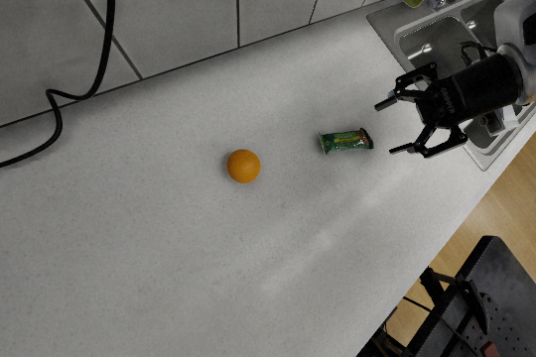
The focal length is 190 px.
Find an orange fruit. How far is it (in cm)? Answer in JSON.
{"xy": [245, 170], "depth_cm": 30.5}
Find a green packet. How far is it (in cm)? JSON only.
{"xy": [358, 142], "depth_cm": 41.1}
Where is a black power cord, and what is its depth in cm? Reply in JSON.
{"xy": [106, 50], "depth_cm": 20.7}
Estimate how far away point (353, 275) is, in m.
0.363
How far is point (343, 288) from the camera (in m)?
0.353
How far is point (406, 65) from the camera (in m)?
0.537
